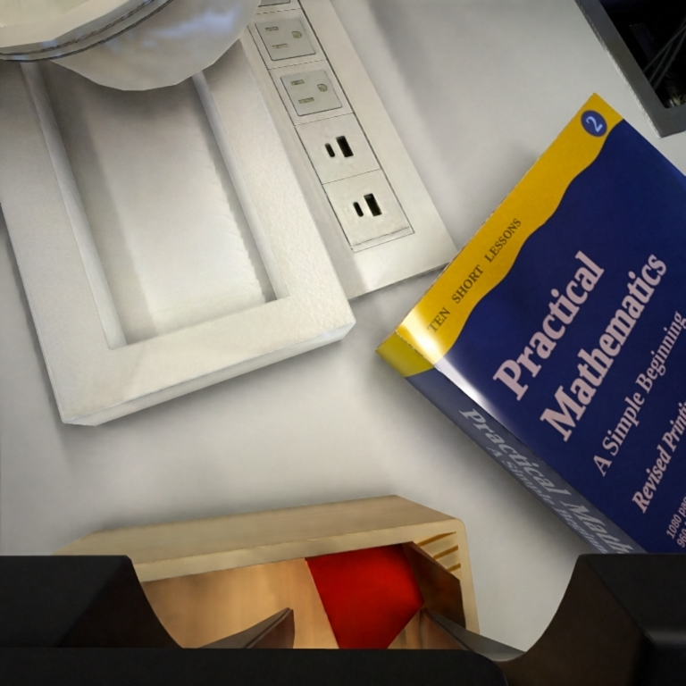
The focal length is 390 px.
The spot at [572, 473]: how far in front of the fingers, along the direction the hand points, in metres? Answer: Something like 0.038m.
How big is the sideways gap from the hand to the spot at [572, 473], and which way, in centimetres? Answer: I'd say 8.9cm right.
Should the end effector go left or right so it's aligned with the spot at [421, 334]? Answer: That's right.
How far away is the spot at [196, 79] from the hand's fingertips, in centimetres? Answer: 25.0cm away.
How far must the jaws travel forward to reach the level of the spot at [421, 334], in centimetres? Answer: About 5.2cm along the axis.
